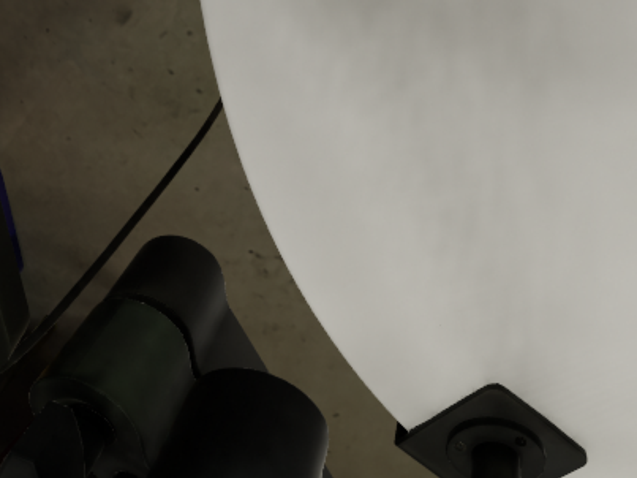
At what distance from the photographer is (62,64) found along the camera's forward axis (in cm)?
112.9

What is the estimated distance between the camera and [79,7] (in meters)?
1.063

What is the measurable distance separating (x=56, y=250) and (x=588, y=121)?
1.289 metres

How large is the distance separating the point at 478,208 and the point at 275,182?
0.103 m

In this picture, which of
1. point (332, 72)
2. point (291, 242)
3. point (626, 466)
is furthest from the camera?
point (626, 466)

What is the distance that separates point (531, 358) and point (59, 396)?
300 millimetres

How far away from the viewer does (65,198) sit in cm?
129.8

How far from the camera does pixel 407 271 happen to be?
1.179ft

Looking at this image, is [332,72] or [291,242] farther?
[291,242]

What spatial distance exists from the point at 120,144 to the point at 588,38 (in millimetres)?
1044

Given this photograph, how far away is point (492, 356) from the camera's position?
1.243 ft

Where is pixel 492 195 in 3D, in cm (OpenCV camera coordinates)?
(8.3, -2.1, 32.4)

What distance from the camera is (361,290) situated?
1.224ft

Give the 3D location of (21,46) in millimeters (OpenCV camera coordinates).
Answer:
(-534, -345, 1126)

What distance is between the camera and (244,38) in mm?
306

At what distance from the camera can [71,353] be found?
0.128 meters

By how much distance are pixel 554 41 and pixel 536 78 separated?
17 millimetres

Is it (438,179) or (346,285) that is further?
(346,285)

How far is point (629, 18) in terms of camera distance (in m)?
0.269

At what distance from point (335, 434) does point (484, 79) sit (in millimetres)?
1317

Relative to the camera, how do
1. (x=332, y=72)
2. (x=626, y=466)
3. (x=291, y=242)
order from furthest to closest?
(x=626, y=466) → (x=291, y=242) → (x=332, y=72)

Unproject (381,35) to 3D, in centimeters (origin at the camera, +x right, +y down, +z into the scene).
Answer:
(2.8, -9.1, 29.2)

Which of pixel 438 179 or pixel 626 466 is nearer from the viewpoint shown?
pixel 438 179
